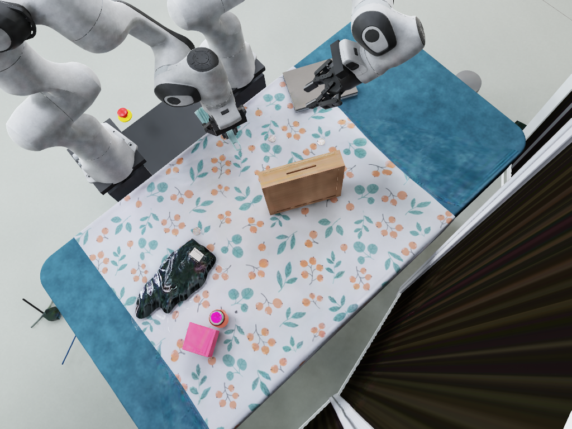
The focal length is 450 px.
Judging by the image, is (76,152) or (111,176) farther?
(111,176)

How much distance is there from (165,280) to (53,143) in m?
0.463

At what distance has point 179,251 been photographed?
4.338 feet

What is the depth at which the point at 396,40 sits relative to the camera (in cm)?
102.7

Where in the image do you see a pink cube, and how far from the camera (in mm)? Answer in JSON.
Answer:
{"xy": [198, 337], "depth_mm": 1190}

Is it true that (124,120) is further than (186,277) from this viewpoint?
Yes

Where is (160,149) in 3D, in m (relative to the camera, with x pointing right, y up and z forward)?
(-0.582, 0.298, 2.092)

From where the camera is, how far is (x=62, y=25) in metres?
0.847

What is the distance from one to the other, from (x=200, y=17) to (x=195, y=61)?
0.714ft

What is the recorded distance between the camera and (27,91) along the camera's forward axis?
3.241ft

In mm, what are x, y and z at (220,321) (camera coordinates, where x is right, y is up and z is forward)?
(-176, -286, 1211)

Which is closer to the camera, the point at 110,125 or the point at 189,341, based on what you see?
the point at 189,341

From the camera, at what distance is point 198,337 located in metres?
1.190

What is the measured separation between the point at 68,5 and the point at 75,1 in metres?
0.015

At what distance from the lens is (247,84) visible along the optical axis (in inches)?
58.94

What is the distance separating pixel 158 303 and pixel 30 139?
1.754ft

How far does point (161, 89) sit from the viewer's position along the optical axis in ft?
3.505

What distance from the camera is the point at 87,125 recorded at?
121.3 cm
